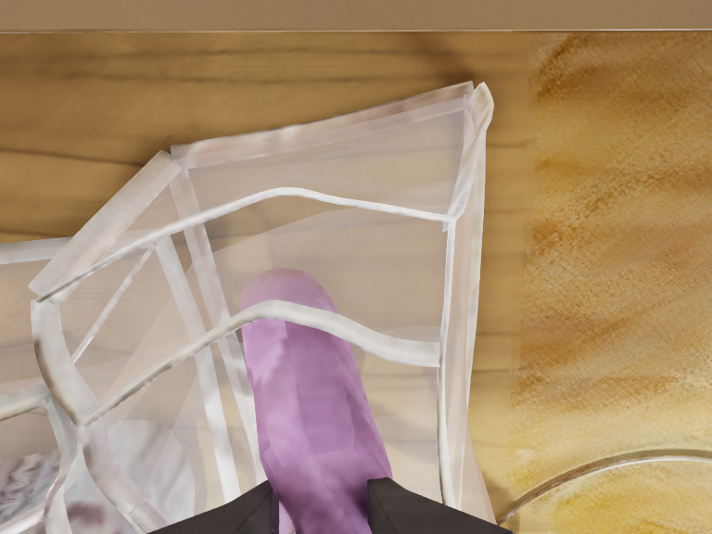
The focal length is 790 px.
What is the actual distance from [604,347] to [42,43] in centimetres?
20.0

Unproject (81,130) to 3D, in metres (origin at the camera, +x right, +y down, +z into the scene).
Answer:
(-0.083, -0.041, 0.239)

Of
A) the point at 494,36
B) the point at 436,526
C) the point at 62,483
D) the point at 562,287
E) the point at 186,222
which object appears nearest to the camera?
the point at 436,526

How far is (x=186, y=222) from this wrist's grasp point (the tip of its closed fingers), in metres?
0.078

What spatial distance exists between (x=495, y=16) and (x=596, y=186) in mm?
78

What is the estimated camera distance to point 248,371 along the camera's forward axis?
0.663 feet

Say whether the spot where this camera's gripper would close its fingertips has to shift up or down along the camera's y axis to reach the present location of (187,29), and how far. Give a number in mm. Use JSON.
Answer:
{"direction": "up", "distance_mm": 114}

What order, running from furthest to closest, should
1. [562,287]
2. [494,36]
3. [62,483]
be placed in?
[562,287] > [494,36] > [62,483]

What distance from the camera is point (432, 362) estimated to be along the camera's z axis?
0.552 ft

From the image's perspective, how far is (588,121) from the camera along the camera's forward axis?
240 mm

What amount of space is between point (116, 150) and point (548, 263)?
0.458 feet

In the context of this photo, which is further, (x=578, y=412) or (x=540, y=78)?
(x=578, y=412)

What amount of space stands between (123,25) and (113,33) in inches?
1.88

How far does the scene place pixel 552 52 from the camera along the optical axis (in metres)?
0.234

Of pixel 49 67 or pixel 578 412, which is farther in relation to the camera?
pixel 578 412

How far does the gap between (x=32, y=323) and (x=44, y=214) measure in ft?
0.279

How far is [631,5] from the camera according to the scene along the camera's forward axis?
0.627ft

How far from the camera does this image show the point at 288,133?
238mm

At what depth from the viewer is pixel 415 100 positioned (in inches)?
9.27

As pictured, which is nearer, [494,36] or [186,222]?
[186,222]

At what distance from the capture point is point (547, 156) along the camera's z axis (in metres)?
0.243

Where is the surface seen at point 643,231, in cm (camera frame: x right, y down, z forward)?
(9.1, -1.1, 25.0)

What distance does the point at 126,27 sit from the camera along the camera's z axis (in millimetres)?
187

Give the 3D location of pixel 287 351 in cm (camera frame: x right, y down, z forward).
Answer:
(-1.7, 2.1, 19.4)

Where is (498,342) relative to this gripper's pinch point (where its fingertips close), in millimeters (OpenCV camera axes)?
(55, -32, 65)

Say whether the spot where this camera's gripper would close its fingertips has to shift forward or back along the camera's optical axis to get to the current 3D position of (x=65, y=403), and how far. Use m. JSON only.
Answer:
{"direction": "back", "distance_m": 0.019}
